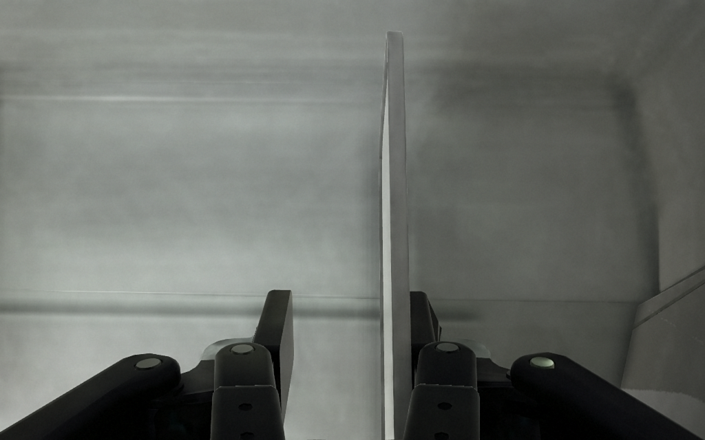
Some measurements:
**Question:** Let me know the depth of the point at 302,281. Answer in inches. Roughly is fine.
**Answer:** About 10 inches.

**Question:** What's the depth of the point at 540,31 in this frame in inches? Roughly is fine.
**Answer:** About 10 inches.

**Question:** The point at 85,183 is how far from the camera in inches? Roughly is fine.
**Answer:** About 10 inches.

